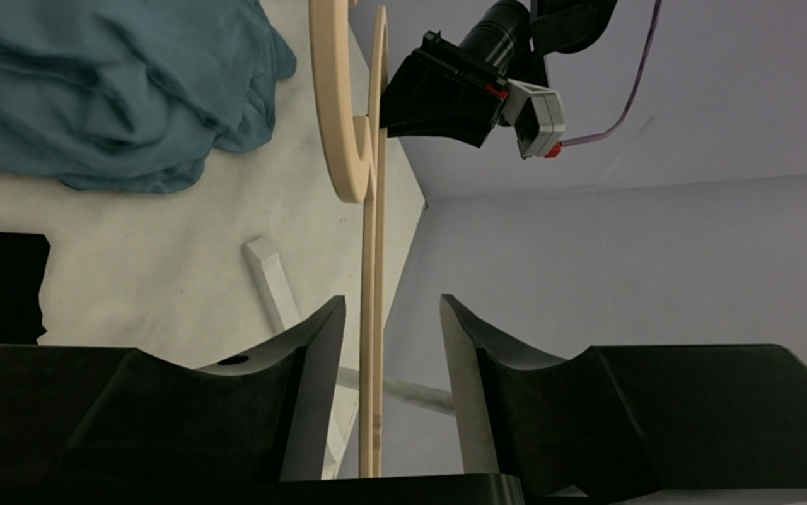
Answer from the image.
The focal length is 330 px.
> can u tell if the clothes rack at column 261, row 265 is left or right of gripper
left
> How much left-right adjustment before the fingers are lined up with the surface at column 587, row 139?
0.21 meters to the right
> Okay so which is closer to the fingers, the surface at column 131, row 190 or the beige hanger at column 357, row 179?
the beige hanger at column 357, row 179
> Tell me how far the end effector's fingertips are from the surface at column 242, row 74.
approximately 0.25 meters
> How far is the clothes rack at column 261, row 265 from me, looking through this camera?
approximately 0.39 meters
